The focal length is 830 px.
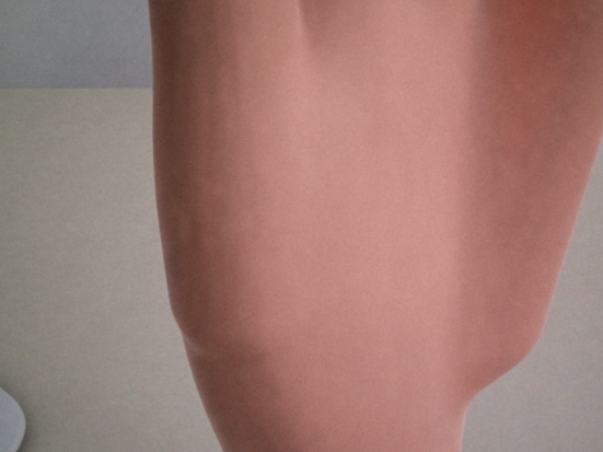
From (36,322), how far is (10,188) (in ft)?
0.43

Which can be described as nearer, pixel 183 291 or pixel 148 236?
pixel 183 291

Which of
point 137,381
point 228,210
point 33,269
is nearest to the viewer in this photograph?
point 228,210

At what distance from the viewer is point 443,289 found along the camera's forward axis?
110mm

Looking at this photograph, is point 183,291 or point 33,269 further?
point 33,269

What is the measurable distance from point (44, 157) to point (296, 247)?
431 mm

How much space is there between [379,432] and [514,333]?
2.8cm

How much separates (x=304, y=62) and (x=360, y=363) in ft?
0.12

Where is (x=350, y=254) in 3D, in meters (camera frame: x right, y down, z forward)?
(0.005, 0.003, 0.091)

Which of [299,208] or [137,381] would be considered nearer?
[299,208]

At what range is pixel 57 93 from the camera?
1.888 ft

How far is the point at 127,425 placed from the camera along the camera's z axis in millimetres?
293

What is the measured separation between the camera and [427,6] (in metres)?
0.10

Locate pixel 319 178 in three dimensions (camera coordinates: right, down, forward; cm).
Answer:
(0.2, -0.5, 8.4)

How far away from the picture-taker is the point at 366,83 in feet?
0.28

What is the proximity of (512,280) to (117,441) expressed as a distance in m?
0.20

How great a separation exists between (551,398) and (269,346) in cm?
22.9

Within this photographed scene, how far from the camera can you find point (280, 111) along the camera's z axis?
77 mm

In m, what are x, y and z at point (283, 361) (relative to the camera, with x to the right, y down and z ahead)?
(-0.002, 0.015, 0.091)

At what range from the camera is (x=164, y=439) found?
286 millimetres

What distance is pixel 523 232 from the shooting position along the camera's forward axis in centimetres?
11.3

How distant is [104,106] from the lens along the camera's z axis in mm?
551

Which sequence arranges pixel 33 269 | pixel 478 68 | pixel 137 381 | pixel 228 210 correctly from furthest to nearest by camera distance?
pixel 33 269 > pixel 137 381 > pixel 478 68 > pixel 228 210
